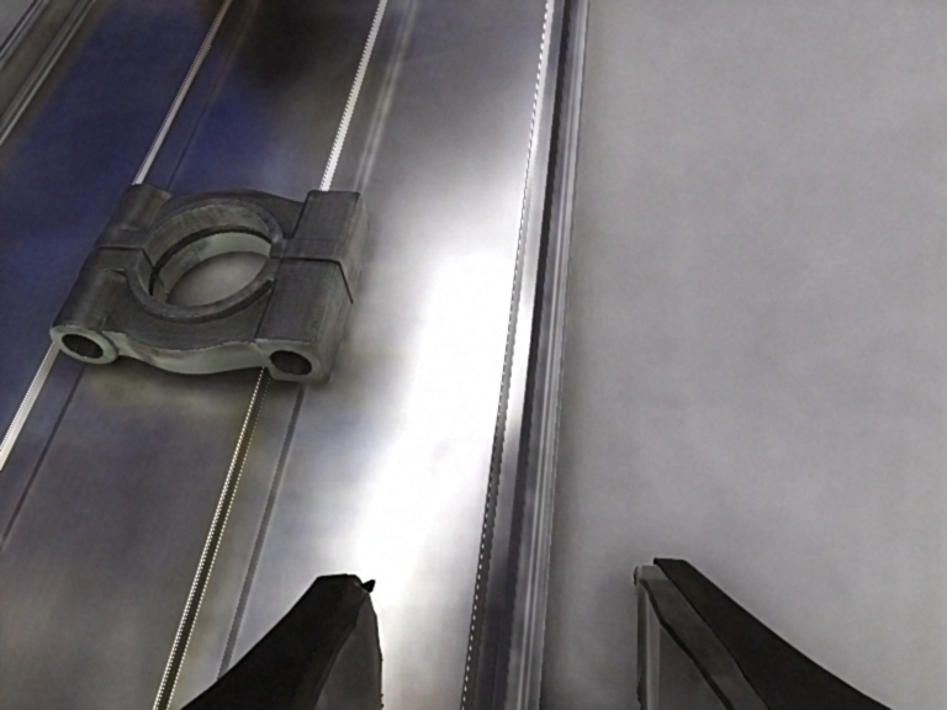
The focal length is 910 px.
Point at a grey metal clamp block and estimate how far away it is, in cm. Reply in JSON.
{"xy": [176, 238], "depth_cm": 17.8}
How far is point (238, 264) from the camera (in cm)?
18.6
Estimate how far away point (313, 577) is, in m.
0.14
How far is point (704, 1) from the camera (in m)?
0.23
